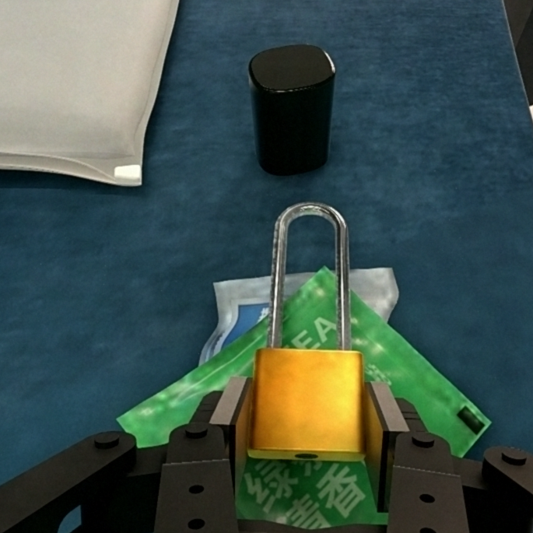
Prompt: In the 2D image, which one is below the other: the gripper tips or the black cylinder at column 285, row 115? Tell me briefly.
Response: In the 2D image, the gripper tips are below the black cylinder at column 285, row 115.

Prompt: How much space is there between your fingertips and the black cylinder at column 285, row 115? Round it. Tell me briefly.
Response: The black cylinder at column 285, row 115 lies roughly 13 centimeters from the fingertips.

